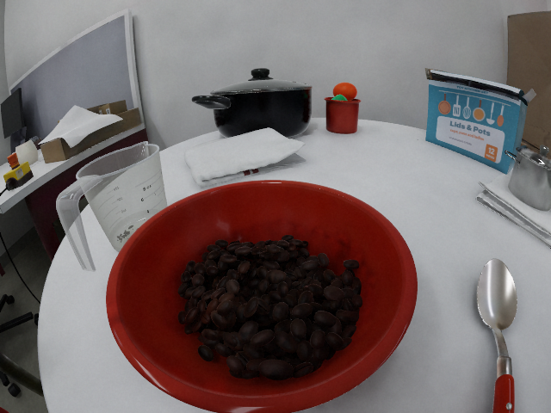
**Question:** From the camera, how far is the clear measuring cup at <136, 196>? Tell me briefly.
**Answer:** 0.173m.

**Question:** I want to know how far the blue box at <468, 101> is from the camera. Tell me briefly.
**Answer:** That's 0.373m.

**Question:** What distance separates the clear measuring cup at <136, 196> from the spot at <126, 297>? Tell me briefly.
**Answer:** Just about 0.097m.

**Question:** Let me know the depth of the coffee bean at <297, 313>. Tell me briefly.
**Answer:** Its depth is about 0.118m.

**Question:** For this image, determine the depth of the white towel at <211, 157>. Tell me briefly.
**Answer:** Maybe 0.377m.

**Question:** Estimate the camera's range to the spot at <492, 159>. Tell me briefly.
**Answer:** 0.360m from the camera.

